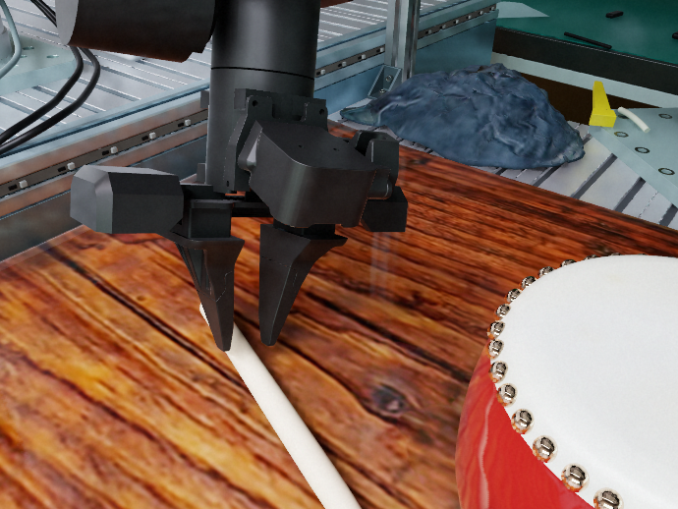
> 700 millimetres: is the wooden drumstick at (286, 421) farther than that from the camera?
Nope
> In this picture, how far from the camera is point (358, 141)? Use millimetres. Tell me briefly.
Looks like 329 millimetres.
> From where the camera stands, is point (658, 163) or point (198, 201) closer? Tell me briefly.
The closer one is point (198, 201).
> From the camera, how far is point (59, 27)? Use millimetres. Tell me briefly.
Point (59, 27) sits about 313 millimetres away.
